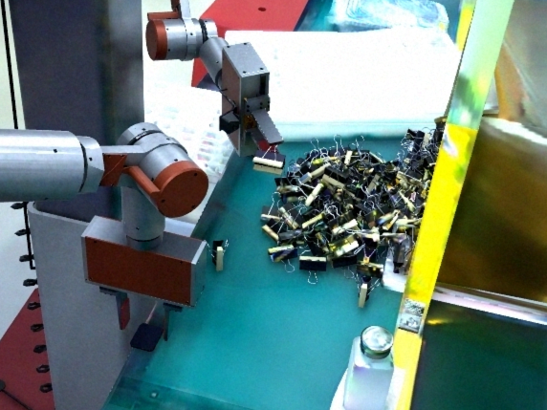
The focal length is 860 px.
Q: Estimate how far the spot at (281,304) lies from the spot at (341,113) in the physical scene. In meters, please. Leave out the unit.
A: 0.45
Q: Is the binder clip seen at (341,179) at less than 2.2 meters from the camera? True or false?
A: true
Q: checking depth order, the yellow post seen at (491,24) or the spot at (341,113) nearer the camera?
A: yellow post seen at (491,24)
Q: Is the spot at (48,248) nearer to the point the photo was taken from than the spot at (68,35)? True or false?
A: false
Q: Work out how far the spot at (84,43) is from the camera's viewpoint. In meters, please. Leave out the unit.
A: 1.01
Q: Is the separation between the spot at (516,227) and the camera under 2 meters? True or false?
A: true
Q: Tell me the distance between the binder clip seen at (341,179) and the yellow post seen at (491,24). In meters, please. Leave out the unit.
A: 0.51
